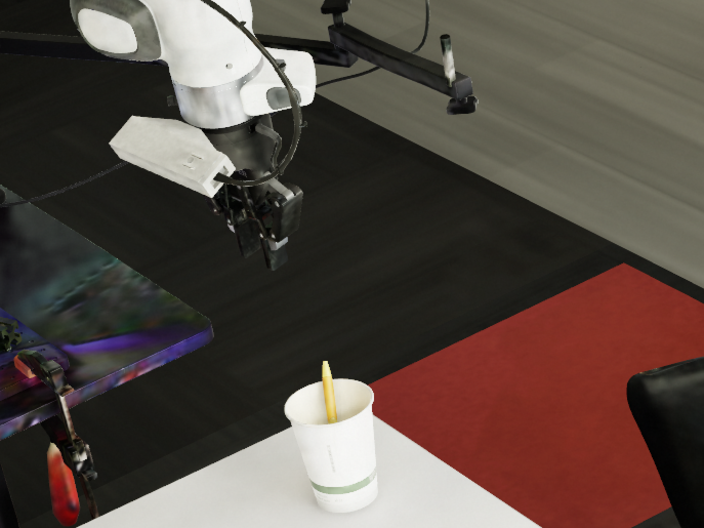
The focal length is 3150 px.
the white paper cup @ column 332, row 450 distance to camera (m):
3.05
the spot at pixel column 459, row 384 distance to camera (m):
4.73
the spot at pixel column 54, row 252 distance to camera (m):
3.51
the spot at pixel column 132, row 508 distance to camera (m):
3.17
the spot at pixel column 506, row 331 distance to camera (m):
4.85
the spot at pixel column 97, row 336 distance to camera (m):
3.32
